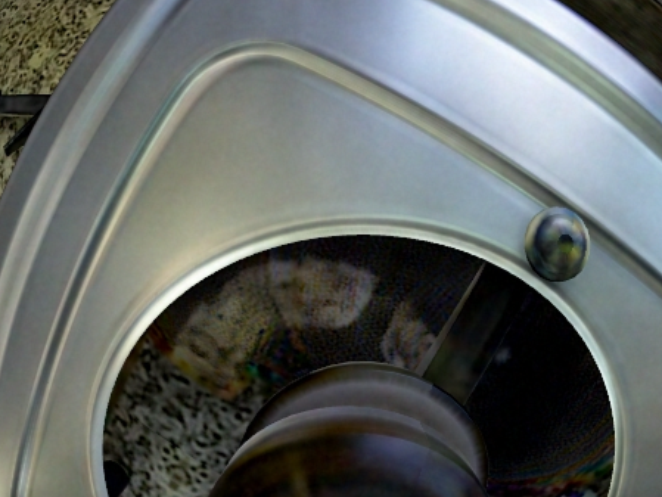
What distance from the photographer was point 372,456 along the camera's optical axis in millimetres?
78

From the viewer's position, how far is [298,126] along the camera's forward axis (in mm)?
95

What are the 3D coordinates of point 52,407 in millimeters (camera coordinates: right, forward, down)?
(-86, 95, 48)

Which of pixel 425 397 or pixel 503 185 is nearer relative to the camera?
pixel 503 185

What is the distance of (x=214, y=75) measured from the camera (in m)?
0.097

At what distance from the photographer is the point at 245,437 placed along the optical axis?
0.115 meters

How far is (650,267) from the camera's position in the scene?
86mm

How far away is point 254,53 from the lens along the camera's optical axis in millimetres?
96

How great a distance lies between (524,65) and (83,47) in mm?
127

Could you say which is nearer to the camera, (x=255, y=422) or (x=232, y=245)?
(x=232, y=245)

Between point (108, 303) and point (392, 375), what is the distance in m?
0.083

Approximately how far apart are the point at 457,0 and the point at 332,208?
6.8 cm

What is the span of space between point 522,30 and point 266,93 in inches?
2.82

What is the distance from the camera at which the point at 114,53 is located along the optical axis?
94mm

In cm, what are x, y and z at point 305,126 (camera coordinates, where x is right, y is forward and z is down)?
(-0.6, 9.4, -3.0)

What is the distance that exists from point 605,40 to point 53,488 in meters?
0.224

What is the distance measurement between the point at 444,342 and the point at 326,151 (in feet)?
0.216

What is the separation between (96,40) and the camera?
94mm

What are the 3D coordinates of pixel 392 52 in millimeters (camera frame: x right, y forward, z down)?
(15, 92, -50)

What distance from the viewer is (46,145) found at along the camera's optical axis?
9.3cm
